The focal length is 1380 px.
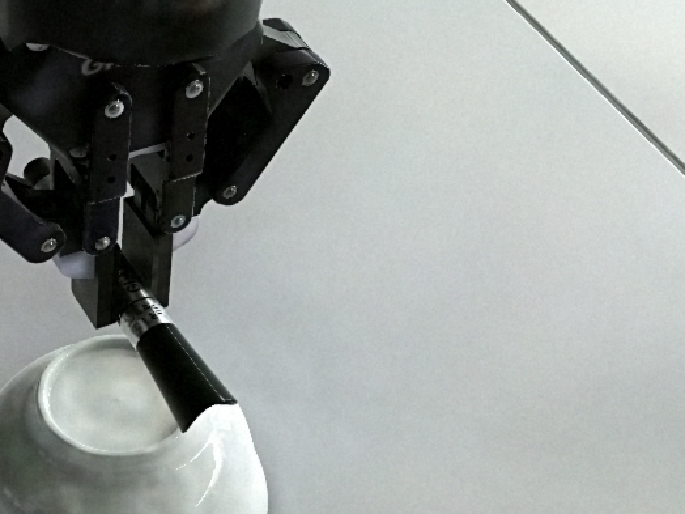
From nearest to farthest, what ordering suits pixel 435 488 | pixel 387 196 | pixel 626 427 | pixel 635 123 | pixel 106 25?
1. pixel 106 25
2. pixel 435 488
3. pixel 626 427
4. pixel 387 196
5. pixel 635 123

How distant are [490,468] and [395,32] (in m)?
0.324

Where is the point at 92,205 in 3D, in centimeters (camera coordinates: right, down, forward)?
(-7.6, -1.6, 42.7)

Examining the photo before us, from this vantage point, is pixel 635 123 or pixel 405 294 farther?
pixel 635 123

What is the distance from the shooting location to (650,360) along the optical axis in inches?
26.15

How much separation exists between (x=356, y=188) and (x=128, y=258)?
258 millimetres

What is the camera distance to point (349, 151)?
0.745 meters

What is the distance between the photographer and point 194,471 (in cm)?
51.8

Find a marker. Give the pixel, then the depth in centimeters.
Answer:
[144, 309], 46.3 centimeters

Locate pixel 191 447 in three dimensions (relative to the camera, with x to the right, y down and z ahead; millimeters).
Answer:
(-56, 72, 520)

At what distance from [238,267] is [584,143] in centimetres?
22.9

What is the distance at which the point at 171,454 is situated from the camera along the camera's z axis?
1.678ft

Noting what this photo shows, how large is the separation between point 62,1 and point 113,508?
21.3 cm

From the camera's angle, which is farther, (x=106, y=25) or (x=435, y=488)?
(x=435, y=488)

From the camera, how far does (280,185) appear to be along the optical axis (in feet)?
2.353

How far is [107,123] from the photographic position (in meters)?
0.402

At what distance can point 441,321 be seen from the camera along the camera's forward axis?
66.3 centimetres

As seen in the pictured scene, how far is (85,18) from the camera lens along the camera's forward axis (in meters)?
0.361
